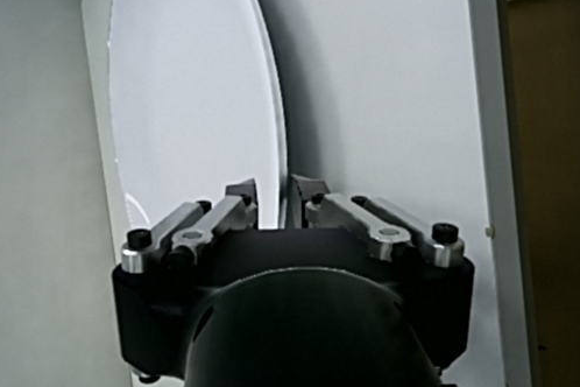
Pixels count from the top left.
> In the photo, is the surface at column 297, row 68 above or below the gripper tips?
above
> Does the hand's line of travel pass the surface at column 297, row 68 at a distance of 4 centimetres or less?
no
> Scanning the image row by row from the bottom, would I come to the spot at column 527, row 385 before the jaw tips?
yes
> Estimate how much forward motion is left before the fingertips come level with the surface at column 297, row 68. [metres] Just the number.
0.02
